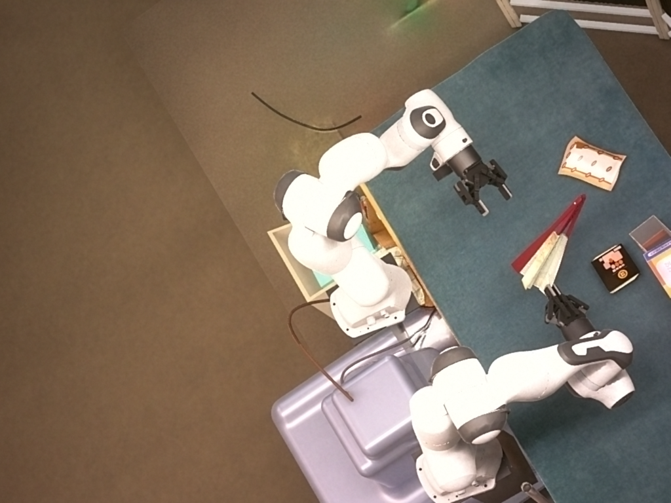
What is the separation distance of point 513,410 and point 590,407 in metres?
0.194

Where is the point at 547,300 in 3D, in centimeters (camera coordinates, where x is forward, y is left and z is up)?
(442.8, -54.0, -12.4)

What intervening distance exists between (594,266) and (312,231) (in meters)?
0.818

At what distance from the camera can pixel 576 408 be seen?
434.0 cm

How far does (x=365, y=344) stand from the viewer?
4917 mm

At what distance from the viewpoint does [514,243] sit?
4.491m

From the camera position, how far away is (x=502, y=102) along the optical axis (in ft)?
15.066

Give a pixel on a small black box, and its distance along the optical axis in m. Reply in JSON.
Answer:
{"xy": [611, 271], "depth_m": 4.365}

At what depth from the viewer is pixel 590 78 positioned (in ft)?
14.873

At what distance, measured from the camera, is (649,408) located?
428.4cm

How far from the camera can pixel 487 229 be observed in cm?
452.2

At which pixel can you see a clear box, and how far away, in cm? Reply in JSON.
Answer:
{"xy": [645, 235], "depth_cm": 426.5}

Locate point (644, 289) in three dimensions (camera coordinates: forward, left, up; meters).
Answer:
(4.358, -0.774, -0.094)

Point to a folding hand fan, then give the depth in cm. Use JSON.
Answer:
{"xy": [535, 269], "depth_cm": 420.1}

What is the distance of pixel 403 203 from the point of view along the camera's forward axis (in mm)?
4611

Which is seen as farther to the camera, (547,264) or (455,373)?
(547,264)

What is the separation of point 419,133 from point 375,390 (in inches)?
28.42

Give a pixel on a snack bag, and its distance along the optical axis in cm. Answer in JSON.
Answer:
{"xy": [597, 168], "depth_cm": 444.6}

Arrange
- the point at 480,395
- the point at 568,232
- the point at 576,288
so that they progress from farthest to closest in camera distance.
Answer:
1. the point at 576,288
2. the point at 568,232
3. the point at 480,395

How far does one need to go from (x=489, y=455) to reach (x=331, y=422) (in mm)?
488
